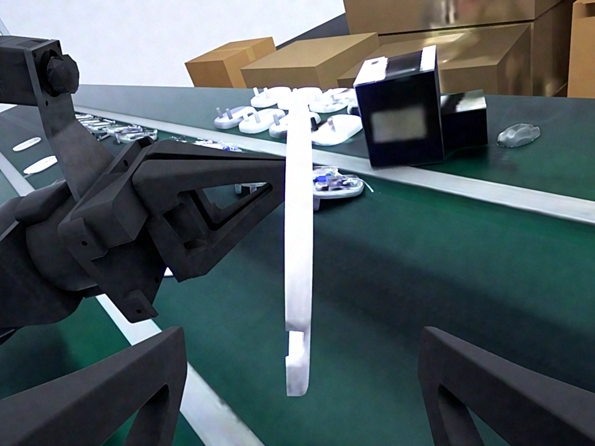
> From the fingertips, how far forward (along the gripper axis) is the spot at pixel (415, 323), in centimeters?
Approximately 28.4cm
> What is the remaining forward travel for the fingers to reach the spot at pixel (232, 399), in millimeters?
Approximately 248mm
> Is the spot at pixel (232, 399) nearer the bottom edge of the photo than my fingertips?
Yes
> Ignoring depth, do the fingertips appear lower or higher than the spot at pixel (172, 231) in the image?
Lower
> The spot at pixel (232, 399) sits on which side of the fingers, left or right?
Left
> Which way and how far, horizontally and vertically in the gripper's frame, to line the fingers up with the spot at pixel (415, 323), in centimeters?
Right by 12.3cm and down by 18.0cm
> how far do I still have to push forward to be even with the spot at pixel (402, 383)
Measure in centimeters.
Approximately 22.1cm
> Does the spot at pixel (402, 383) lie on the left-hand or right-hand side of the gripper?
Right
